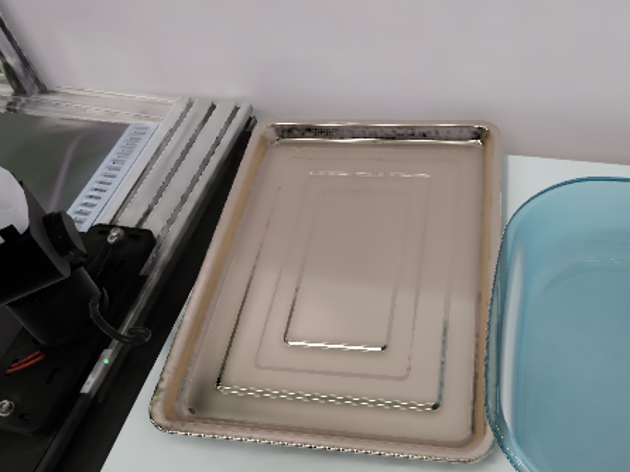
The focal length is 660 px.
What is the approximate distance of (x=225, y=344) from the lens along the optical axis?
56.2cm

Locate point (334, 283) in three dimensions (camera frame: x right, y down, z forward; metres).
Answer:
(0.017, 0.041, 0.580)

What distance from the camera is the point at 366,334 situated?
54.2 centimetres

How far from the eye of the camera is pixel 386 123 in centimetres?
67.8

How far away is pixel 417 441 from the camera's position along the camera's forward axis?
480mm

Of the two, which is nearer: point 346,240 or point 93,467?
point 93,467

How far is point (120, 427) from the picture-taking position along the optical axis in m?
0.554

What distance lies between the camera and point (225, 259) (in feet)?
2.016

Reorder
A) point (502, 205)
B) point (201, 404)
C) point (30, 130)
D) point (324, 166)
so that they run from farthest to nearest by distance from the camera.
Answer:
point (30, 130)
point (324, 166)
point (502, 205)
point (201, 404)

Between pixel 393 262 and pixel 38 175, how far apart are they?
0.416 metres

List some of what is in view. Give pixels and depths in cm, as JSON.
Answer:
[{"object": "silver metal tray", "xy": [301, 276], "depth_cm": 59.1}]

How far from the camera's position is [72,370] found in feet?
1.817

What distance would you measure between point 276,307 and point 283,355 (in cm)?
4.8

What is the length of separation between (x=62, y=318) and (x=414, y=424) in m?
0.290

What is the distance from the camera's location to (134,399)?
56.9 centimetres

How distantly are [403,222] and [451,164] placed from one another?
87 millimetres

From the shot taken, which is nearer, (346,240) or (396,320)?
(396,320)

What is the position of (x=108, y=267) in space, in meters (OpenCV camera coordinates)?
(-0.187, 0.028, 0.619)
